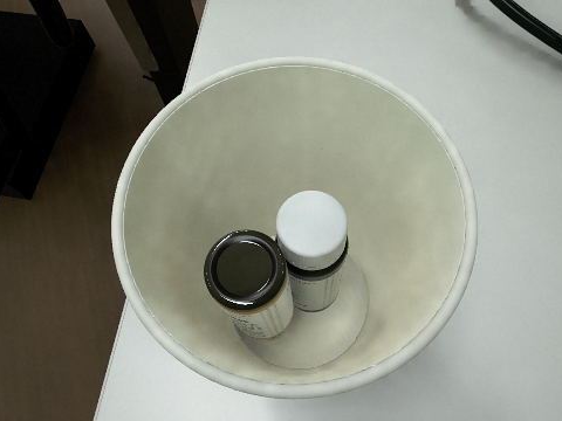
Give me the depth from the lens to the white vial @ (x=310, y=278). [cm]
15.4 cm
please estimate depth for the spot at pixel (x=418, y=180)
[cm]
14.0 cm
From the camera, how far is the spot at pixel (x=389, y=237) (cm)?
17.2 cm
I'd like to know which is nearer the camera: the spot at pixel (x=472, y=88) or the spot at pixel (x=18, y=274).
the spot at pixel (x=472, y=88)
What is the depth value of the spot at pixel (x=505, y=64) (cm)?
26.0 cm
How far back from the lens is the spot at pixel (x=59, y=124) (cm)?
113.4 cm
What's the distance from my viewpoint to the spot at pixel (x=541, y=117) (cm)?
24.7 cm
